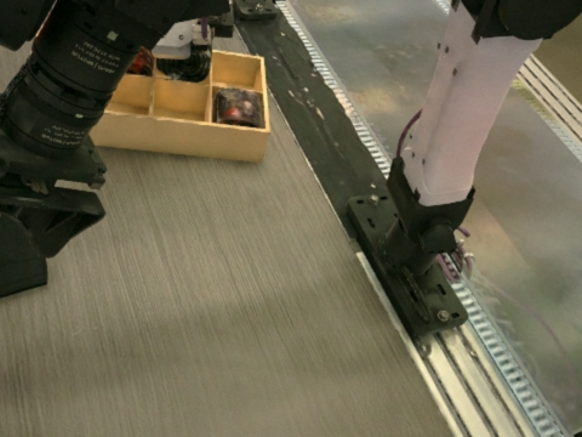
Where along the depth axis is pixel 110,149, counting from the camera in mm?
Approximately 729 millimetres.

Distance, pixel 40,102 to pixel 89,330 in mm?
The distance is about 283 millimetres.

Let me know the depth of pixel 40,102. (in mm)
I'd say 363 millimetres.

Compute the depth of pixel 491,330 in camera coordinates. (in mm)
The depth is 690 millimetres.

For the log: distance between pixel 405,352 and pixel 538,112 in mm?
Best guess: 599 millimetres.

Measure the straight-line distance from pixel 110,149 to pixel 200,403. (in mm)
Close to 351 millimetres.

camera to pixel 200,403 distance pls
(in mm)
Roughly 552 millimetres from the viewpoint.

